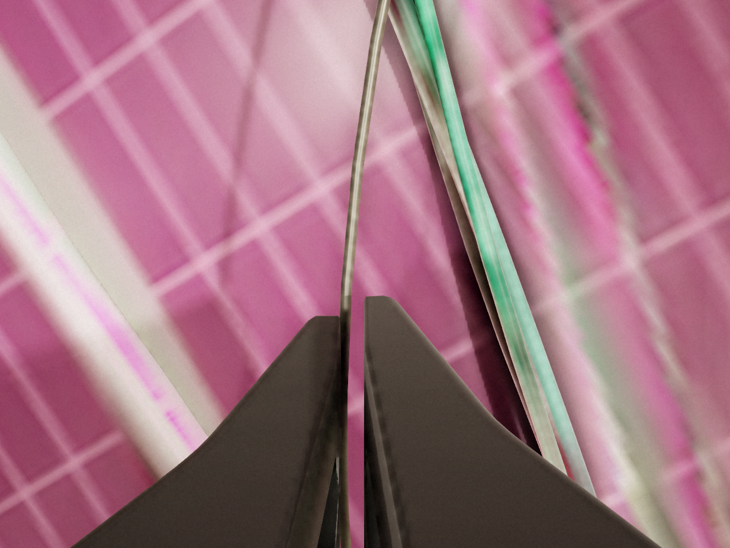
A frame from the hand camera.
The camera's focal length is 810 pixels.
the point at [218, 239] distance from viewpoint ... 12.1 cm.
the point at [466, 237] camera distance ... 11.3 cm.
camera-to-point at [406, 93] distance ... 11.2 cm.
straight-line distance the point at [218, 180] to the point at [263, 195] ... 0.7 cm.
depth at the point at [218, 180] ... 11.9 cm.
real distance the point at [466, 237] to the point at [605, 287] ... 2.1 cm.
